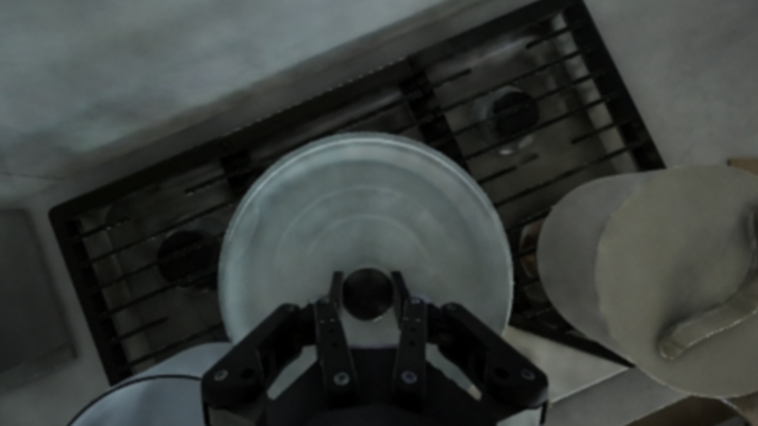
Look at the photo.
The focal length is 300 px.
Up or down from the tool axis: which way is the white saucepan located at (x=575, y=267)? Down.
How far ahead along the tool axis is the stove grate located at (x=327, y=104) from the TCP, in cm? About 20.8 cm.
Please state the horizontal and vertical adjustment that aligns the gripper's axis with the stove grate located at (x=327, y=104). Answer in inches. Left 1.9 in and up 5.6 in.
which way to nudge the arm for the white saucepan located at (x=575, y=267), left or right Right.
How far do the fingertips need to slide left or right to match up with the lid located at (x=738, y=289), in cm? Right 28.9 cm.
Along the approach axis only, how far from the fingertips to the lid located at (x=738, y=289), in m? About 0.015 m.
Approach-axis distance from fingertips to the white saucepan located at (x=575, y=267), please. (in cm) About 7.2 cm.
